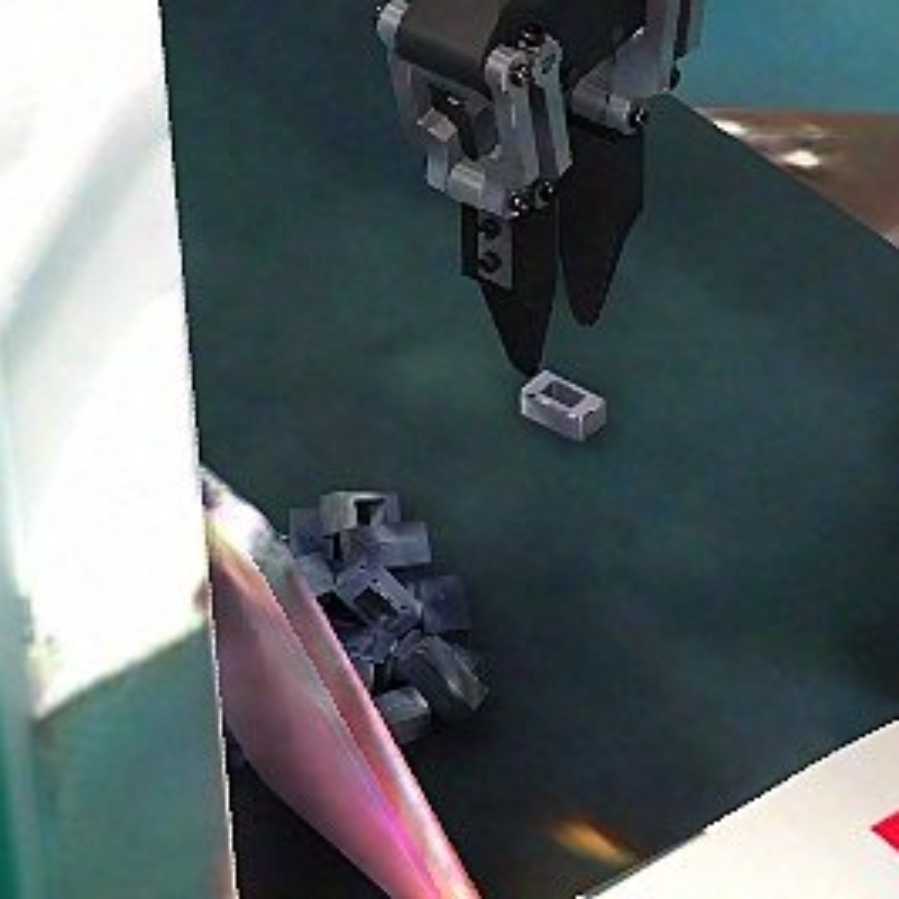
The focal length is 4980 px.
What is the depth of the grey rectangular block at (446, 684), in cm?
116.2
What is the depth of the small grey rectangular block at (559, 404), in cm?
125.9
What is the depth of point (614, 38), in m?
1.184
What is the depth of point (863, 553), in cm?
121.3
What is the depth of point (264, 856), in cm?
113.9
